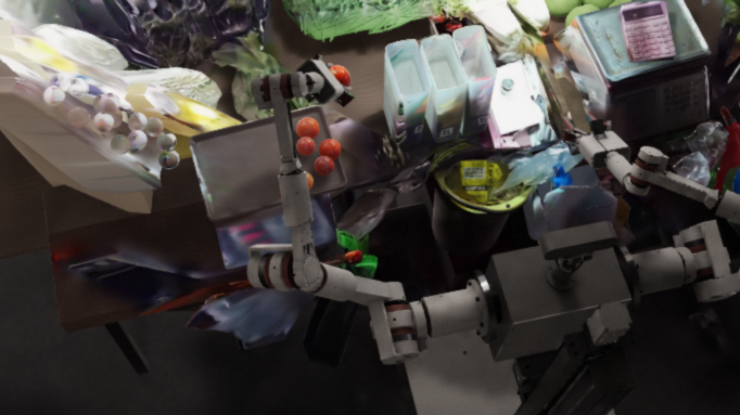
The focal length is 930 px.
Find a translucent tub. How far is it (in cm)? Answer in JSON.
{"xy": [469, 55], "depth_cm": 235.9}
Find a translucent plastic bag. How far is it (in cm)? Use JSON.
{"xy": [533, 173], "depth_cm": 236.9}
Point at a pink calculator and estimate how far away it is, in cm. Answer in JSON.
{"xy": [639, 21], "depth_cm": 222.9}
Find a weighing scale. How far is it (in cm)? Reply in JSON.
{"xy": [632, 101], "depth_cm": 223.5}
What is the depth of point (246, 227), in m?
2.13
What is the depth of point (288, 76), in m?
1.69
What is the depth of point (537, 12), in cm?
242.7
